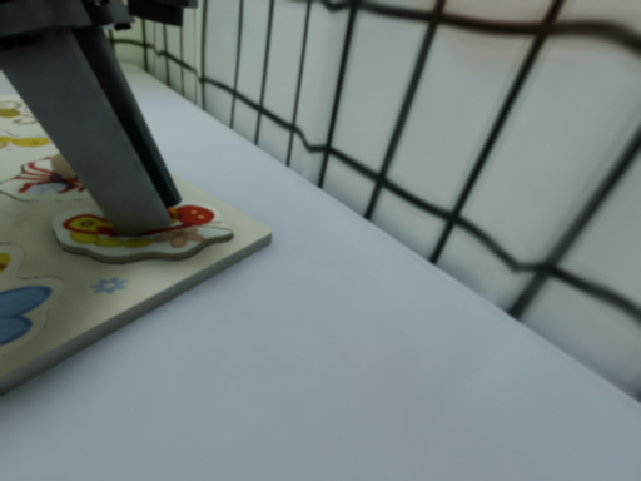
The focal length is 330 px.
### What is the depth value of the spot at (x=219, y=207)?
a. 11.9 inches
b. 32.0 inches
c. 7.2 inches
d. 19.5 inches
c

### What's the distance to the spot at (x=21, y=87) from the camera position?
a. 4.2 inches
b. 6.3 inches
a

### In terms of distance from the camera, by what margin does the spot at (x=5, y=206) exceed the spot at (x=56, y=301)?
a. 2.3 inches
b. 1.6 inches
b

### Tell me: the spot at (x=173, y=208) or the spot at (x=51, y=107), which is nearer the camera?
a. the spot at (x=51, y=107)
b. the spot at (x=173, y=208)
a

